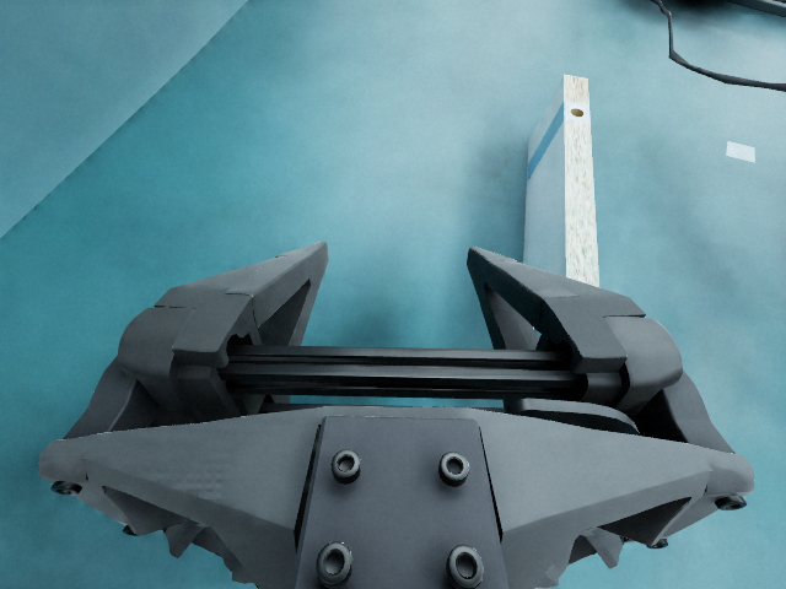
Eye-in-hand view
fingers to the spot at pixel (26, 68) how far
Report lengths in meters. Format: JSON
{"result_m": 0.257}
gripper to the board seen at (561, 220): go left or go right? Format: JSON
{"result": "right"}
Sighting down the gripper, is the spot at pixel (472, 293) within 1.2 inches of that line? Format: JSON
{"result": false}
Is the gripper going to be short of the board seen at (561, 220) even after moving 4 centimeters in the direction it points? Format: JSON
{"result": false}
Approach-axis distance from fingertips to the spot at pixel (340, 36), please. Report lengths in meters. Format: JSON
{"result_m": 0.250}
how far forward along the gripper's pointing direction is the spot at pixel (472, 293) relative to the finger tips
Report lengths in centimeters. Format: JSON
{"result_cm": 2.5}
